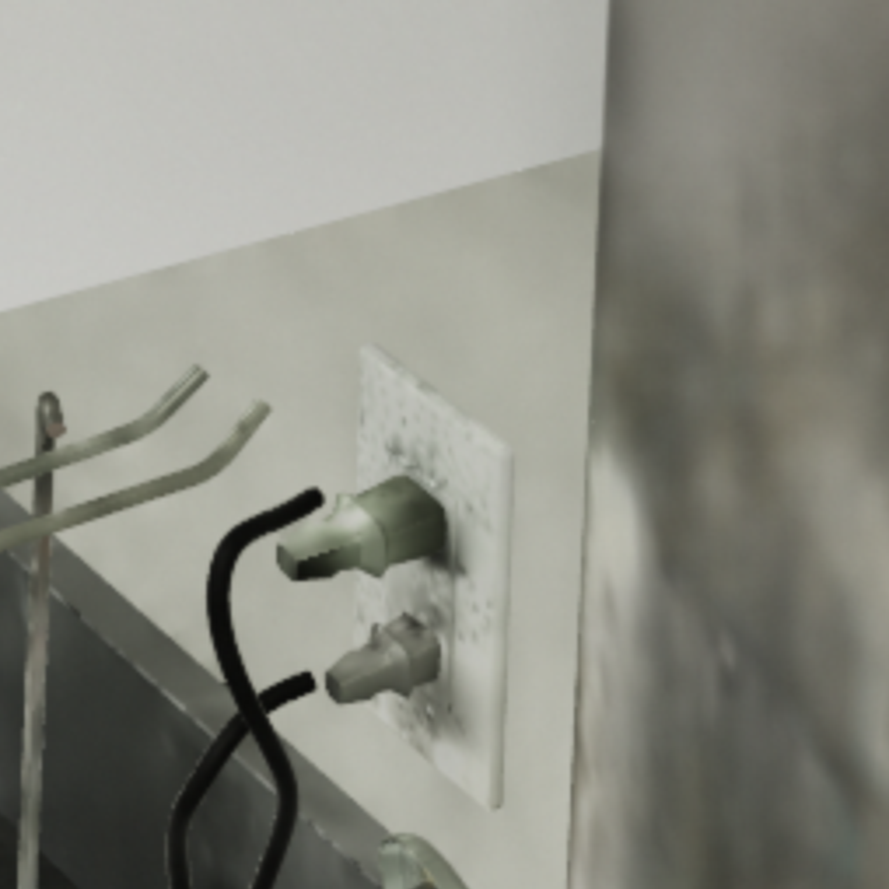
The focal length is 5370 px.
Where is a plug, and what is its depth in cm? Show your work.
Location: (372, 666)
Edges: (351, 703), (426, 628)
Size in the image = sqrt((426 - 351)^2 + (703 - 628)^2) = 106 px
Actual size ≈ 3.0 cm
Depth = focal length * actual size / size in the image = 5370 * 3.0 / 106 = 152.0 cm
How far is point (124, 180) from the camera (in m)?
1.076
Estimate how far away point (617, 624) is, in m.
1.034
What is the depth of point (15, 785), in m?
1.729
